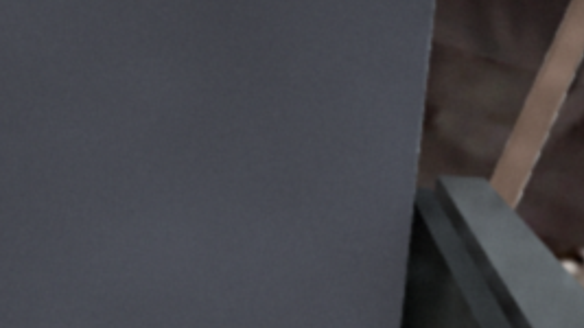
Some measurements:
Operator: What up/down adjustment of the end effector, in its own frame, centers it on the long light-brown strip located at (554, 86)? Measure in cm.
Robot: Down: 3.7 centimeters.
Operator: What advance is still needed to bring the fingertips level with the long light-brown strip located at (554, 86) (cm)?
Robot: 18.0 centimeters.
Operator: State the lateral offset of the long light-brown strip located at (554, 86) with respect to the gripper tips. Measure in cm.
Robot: Right: 9.9 centimeters.
